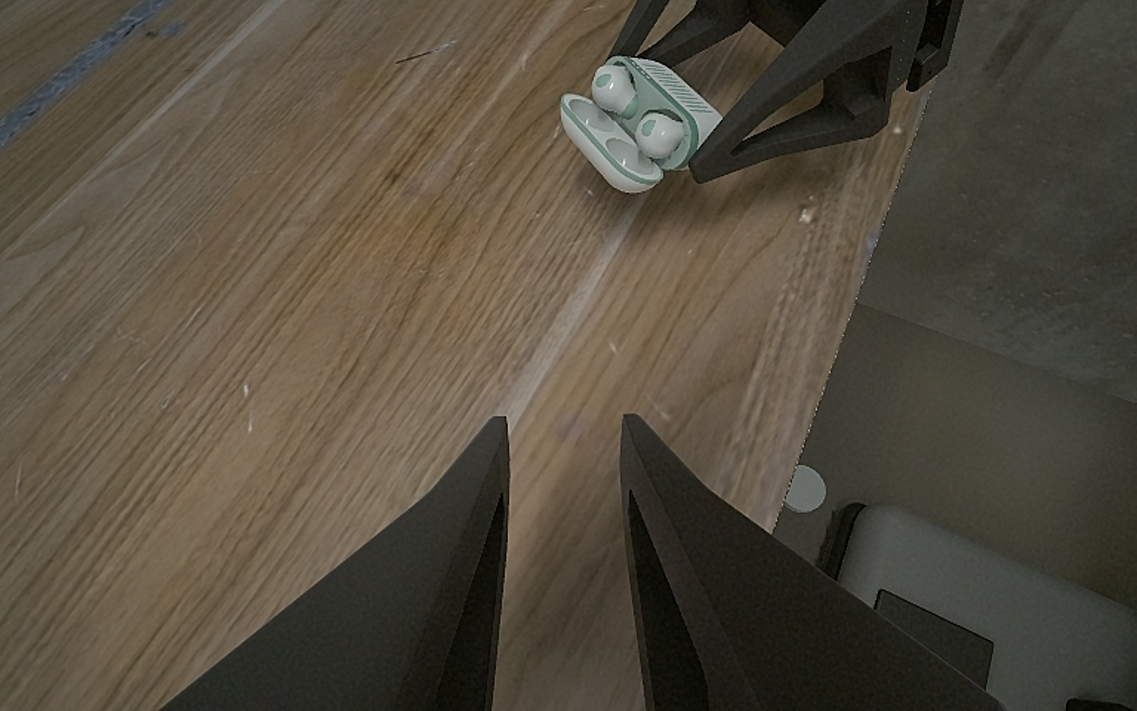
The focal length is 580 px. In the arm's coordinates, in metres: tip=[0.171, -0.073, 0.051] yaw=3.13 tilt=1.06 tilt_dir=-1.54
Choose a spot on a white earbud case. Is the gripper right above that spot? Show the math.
White earbud case: pixel (615, 135)
Going straight down, the gripper lands at: (584, 534)
Offset right in the picture ≈ 0.018 m
Offset up in the picture ≈ 0.145 m
Picture right, in the arm's axes = (cos(yaw), sin(yaw)) = (cos(3.13), sin(3.13)) = (-1.000, 0.012)
Picture up, in the arm's axes = (-sin(yaw), cos(yaw)) = (-0.012, -1.000)
Move = offset right · picture right + offset up · picture up = 0.018 · (-1.000, 0.012) + 0.145 · (-0.012, -1.000) = (-0.020, -0.145) m
Goal = tip + move = (0.171, -0.073) + (-0.020, -0.145) = (0.151, -0.218) m
Distance to move = √((-0.020)² + (-0.145)²) = 0.146 m
Lined up (within 0.02 m)? 0.146 ≥ 0.02, so no
